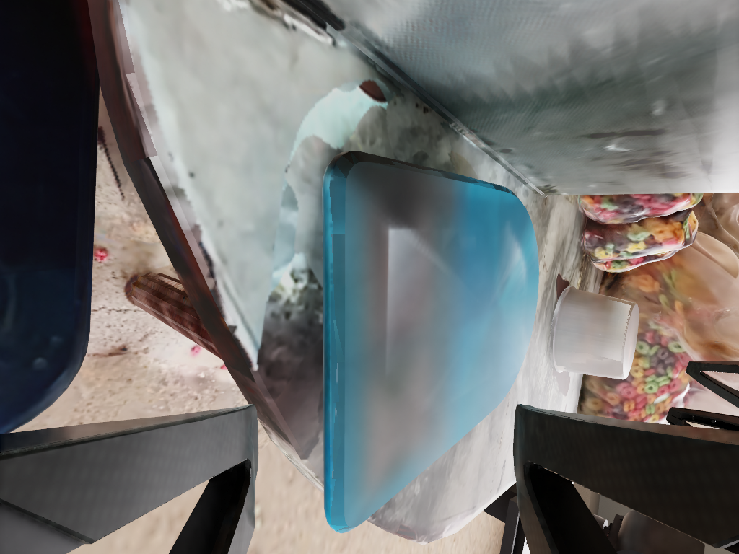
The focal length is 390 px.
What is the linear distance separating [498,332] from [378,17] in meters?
0.18

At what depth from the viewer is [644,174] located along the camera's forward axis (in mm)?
282

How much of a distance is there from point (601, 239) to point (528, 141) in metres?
0.31

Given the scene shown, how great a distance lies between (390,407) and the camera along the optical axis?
0.17m

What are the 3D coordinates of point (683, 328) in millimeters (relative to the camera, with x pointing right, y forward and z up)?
(429, 531, -70)

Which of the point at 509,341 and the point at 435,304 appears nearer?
the point at 435,304

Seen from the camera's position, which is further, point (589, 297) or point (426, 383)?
point (589, 297)

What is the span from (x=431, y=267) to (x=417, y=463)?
0.310 ft

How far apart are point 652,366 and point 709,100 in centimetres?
48.2

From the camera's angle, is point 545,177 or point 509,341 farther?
point 545,177

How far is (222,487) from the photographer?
0.228ft

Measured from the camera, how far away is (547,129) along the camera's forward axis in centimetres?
23.6

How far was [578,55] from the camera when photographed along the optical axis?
0.16 m

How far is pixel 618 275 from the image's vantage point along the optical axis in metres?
0.59

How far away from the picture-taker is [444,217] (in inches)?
7.15

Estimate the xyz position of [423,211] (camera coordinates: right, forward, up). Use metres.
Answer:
(0.024, 0.169, 0.028)

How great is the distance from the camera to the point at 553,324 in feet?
1.48
